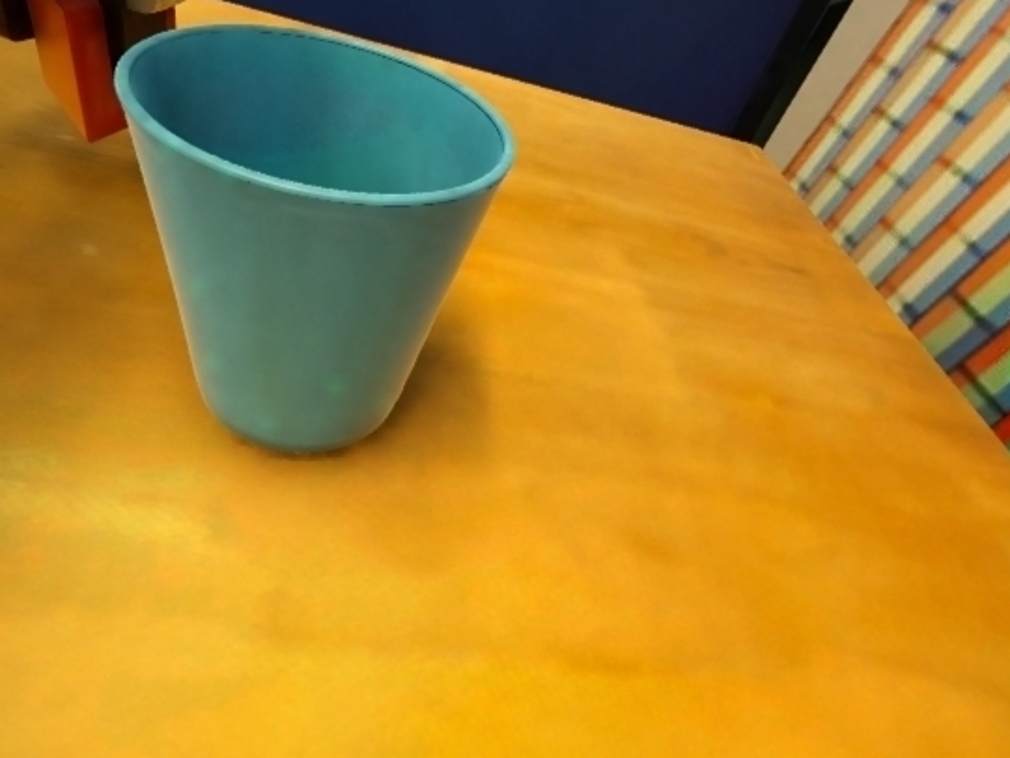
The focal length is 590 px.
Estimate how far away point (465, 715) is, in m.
0.125
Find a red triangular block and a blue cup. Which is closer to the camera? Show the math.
Red triangular block: at (83, 56), depth ≈ 18.1 cm
Blue cup: at (312, 284), depth ≈ 10.9 cm
Comparison: 10.9 < 18.1
Answer: blue cup
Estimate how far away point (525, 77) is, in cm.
57.0
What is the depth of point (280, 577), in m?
0.136
